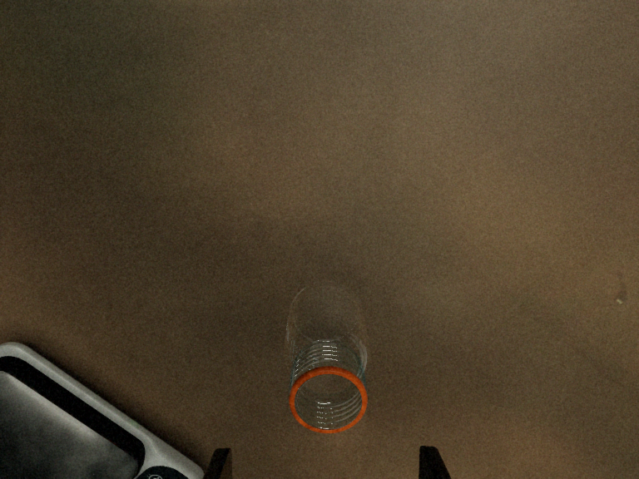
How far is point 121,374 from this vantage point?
0.33m

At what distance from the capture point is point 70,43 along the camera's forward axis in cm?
25.1

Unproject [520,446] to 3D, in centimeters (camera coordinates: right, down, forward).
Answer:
(17.6, 18.1, 34.9)

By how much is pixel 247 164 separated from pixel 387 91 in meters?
0.10

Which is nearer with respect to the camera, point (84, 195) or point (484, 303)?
point (84, 195)

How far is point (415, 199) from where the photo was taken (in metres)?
0.28

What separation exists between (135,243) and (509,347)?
0.30 metres

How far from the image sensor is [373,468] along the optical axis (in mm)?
357

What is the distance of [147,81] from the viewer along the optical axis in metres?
0.26

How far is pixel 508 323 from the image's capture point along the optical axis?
0.31m

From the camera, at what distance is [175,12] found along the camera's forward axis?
0.24 meters

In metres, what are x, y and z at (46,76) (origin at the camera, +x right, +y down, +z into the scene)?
(-0.176, -0.105, 0.257)

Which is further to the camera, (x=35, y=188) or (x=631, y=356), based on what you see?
(x=631, y=356)

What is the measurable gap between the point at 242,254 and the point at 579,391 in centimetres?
29.8

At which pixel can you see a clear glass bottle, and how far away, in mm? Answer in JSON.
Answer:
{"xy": [335, 362], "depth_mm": 214}

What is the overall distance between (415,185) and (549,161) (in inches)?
3.61

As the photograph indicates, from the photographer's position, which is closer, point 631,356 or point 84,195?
point 84,195

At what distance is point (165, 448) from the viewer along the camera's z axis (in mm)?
331
